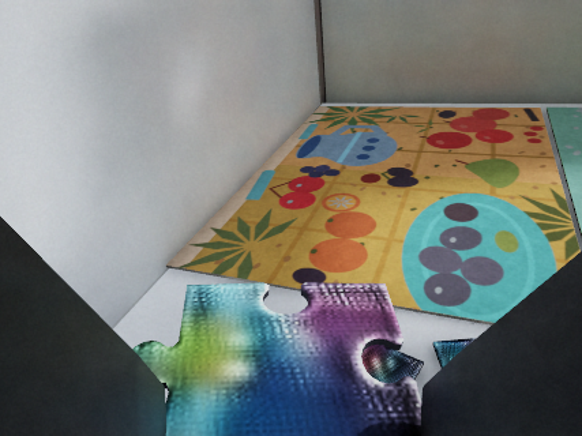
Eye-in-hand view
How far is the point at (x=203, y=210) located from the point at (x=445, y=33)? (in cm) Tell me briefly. It comes to 31.8 cm.
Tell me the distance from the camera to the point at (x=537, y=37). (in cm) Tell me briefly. I'd say 42.5 cm.
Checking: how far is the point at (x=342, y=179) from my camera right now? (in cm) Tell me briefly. 34.7 cm from the camera.
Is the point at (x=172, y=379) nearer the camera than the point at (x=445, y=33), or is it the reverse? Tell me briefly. Pretty sure it's the point at (x=172, y=379).
